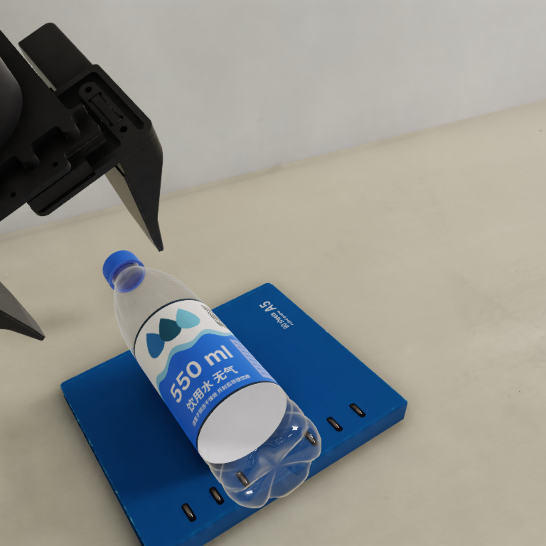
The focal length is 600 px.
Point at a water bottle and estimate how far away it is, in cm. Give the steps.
Pixel: (174, 339)
Endpoints: (166, 404), (246, 349)
Size in the image = √((246 - 166)² + (404 - 349)²) = 97 px
Actual size ≈ 6.0 cm
Distance = focal length × actual size / size in the image = 600 × 6.0 / 97 = 37.1 cm
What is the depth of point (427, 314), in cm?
47.0
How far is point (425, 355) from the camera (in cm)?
44.1
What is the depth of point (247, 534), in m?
0.356
